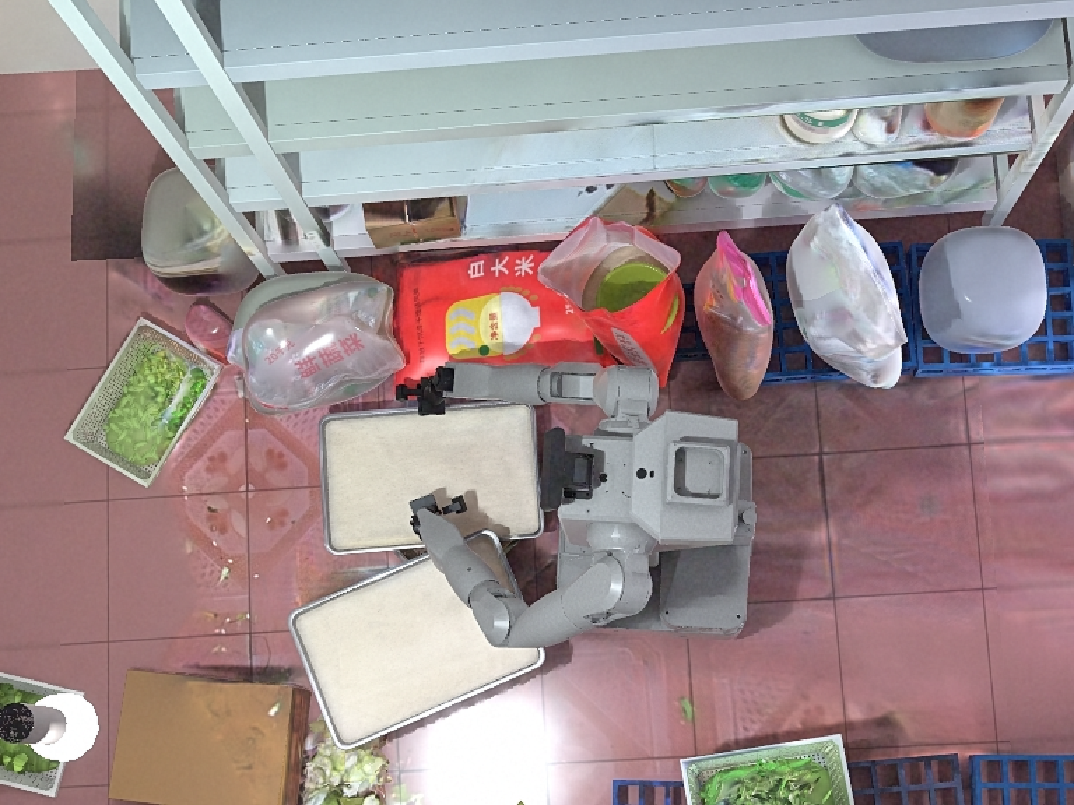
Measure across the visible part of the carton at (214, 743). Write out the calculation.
Physical span ≈ 49.1 cm
Opposite edges: (117, 734), (303, 753)
Apparent span = √((303 − 117)² + (753 − 734)²) = 187 px
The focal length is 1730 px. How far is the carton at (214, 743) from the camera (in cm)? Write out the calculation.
Depth = focal length × physical span ÷ apparent span = 1730 × 49.1 ÷ 187 = 454.2 cm
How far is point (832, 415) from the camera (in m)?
4.848
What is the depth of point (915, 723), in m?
4.657
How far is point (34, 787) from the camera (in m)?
4.669
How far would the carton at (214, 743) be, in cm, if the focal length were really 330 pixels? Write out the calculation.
Depth = focal length × physical span ÷ apparent span = 330 × 49.1 ÷ 187 = 86.6 cm
